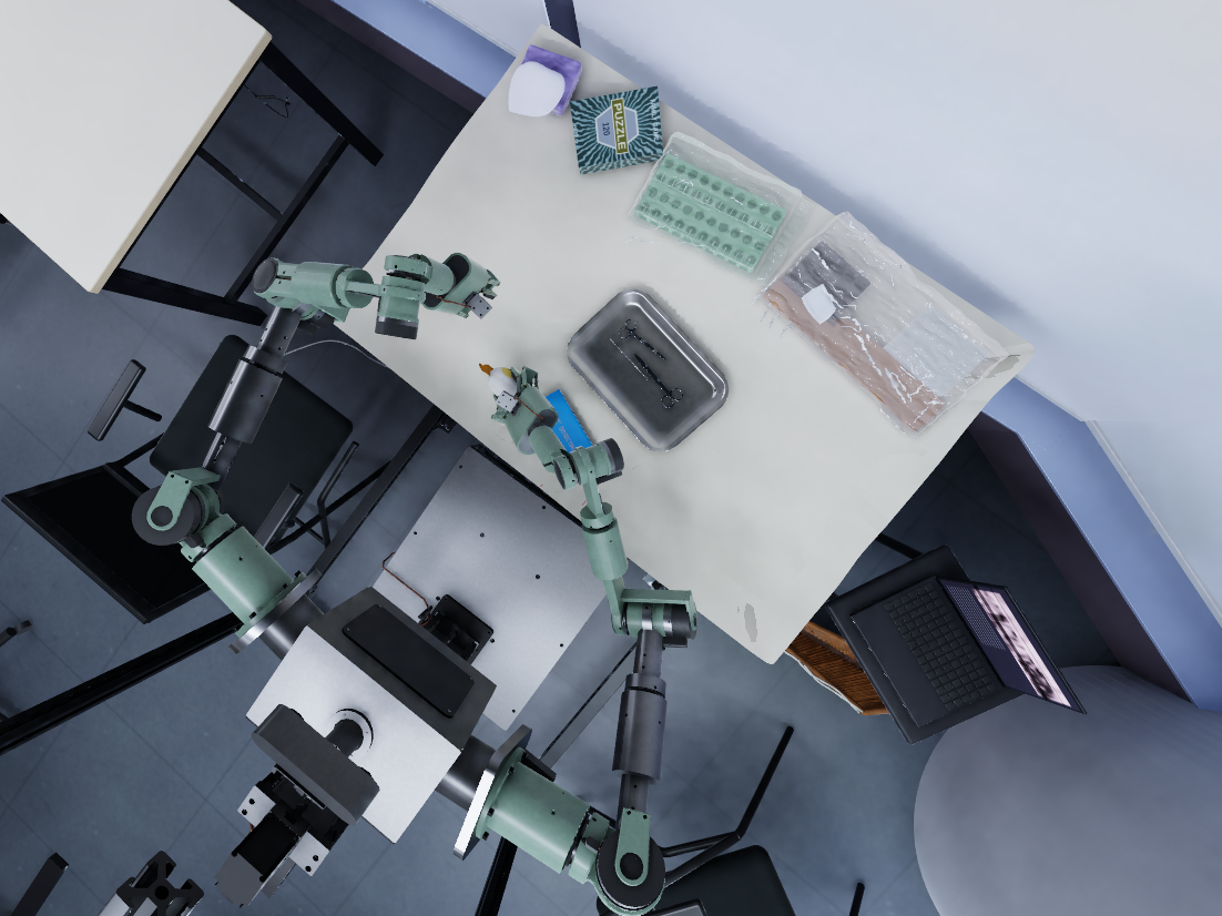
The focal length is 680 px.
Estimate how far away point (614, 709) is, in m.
2.15
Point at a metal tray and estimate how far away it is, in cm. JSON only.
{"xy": [685, 362], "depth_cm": 137.6}
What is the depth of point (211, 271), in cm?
241.0
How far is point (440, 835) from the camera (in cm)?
225.7
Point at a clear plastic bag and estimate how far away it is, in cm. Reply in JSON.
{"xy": [898, 335], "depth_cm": 125.6}
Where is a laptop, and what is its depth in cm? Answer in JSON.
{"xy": [938, 665], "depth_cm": 150.1}
